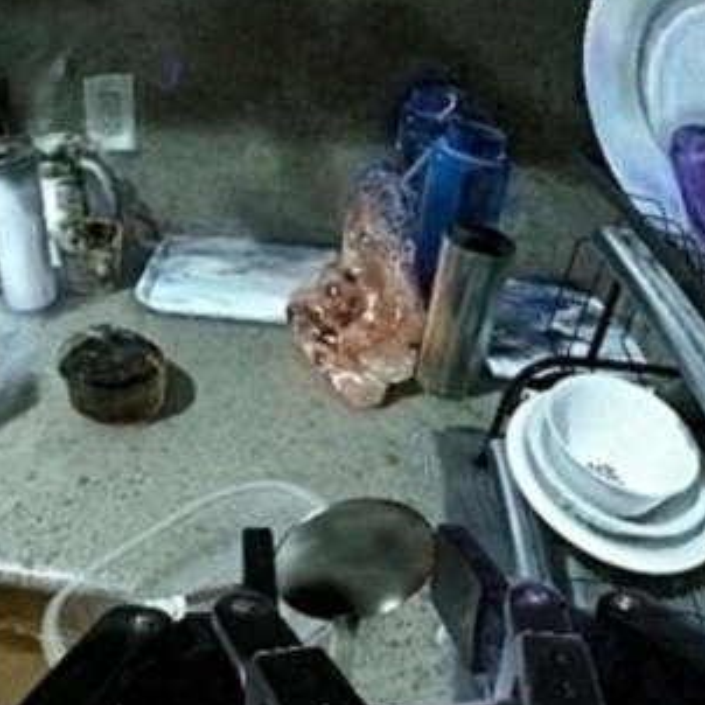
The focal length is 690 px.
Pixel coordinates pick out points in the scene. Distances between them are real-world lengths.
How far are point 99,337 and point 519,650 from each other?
0.676 meters

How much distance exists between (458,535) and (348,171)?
849 millimetres

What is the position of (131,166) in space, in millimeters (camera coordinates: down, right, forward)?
(-275, -308, 940)

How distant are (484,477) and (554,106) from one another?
534 mm

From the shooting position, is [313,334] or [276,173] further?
[276,173]

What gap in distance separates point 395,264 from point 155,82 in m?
0.416

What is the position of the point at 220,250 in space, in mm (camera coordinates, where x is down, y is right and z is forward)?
(-152, -190, 998)

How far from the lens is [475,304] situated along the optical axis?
0.701m

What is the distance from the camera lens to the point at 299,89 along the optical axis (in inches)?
34.90

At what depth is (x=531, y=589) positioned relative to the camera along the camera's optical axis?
0.432ft

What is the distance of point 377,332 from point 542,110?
0.413m

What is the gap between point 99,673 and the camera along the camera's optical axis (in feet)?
0.303

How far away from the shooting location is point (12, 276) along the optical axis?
31.05 inches

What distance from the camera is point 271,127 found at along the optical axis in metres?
0.916

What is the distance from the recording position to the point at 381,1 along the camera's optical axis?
0.819 meters

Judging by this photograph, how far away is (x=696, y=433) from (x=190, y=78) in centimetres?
75.7

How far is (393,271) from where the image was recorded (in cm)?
79.9

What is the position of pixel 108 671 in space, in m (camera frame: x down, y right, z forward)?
(0.049, -0.037, 0.093)

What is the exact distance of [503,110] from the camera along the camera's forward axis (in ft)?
2.965

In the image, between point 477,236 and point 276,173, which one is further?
point 276,173
